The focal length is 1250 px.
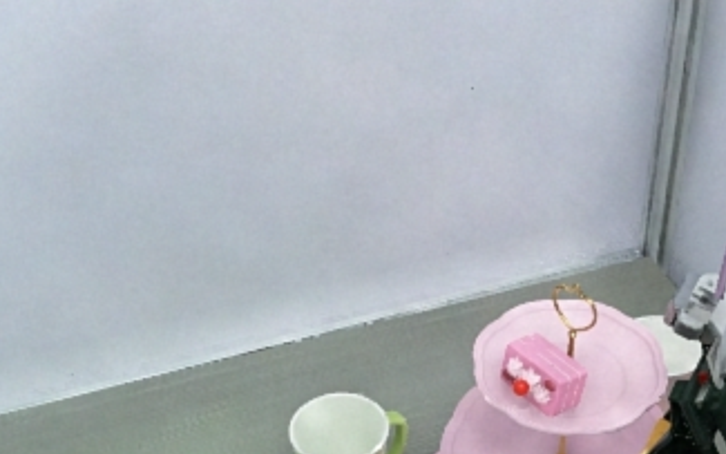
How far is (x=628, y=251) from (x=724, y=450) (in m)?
0.34

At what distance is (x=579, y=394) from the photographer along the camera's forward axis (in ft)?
3.18

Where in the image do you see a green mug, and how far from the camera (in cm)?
(347, 437), 113.8 cm

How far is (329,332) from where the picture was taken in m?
1.38

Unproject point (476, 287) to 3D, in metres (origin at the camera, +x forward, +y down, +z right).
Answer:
(1.422, 0.069, 0.130)

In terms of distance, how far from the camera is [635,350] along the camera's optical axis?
101.6cm

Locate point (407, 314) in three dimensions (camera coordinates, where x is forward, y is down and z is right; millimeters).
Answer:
(1400, 98, 50)

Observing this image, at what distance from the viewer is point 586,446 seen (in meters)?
1.08

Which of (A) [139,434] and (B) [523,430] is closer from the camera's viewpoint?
(B) [523,430]

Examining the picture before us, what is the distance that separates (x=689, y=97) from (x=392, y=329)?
0.41m

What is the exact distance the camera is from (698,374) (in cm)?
90.6

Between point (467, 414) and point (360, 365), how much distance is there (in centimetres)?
23.3

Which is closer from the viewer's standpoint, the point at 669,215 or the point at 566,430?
the point at 566,430

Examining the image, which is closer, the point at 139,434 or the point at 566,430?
the point at 566,430

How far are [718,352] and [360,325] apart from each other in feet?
1.87

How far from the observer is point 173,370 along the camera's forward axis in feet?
4.38

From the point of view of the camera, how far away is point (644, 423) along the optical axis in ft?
3.55

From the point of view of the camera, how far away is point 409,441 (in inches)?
47.95
